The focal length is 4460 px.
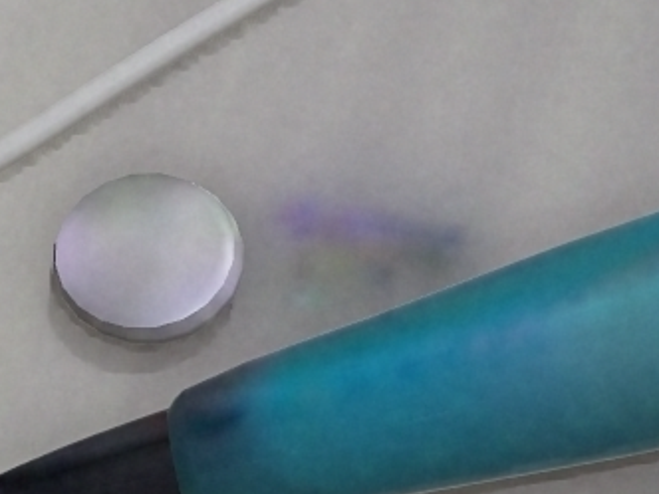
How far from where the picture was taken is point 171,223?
454 mm

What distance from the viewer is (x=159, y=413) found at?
43.7 cm

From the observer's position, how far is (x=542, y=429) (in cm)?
42.6

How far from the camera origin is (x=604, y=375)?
0.423 m

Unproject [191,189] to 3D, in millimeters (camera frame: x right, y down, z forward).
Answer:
(-14, -6, 456)

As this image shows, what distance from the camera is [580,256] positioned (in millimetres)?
427

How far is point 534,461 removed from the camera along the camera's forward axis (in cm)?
42.9

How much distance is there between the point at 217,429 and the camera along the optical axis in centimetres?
43.1

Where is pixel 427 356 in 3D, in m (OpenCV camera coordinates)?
(0.009, 0.010, 0.427)

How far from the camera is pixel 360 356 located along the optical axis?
0.429 meters

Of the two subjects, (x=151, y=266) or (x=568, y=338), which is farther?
(x=151, y=266)

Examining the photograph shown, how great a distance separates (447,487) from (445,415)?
1.0 cm

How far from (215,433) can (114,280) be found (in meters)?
0.028

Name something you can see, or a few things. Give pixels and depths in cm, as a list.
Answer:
- teal soldering iron (656, 371): 42.2 cm
- small silvery disc (191, 248): 45.3 cm
